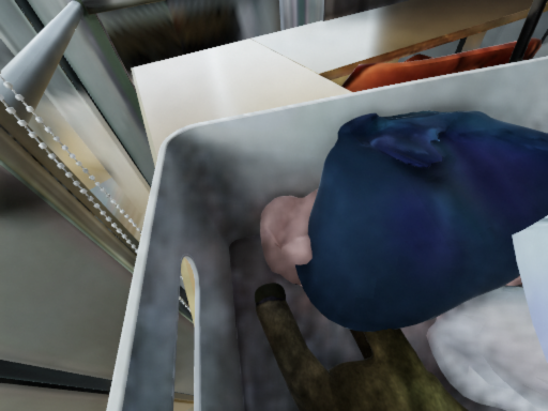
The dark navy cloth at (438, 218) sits 6 inches from the camera.
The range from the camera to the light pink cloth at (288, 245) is 8 inches.
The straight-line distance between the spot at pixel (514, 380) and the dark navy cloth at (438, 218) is 4 inches.
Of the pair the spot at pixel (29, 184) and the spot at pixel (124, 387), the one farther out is the spot at pixel (29, 184).
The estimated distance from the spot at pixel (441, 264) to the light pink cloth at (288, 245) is 4 inches.
